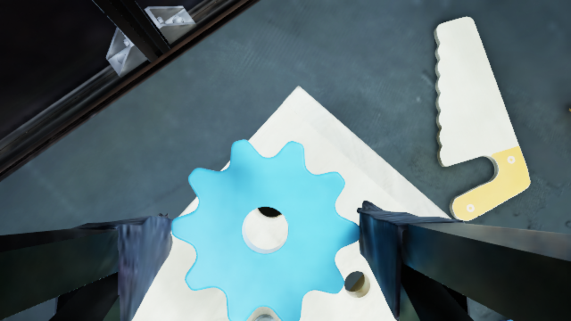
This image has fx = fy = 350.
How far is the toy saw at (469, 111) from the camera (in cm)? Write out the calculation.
Physical size ≈ 17.0 cm
Opposite edges: (448, 21), (493, 208)
Size in the image = √((493 − 448)² + (208 − 21)²) = 192 px
Depth = focal length × physical size ÷ size in the image = 350 × 17.0 ÷ 192 = 31.0 cm
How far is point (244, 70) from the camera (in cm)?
31.6
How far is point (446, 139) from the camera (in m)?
0.305
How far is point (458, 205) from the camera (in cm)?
29.9
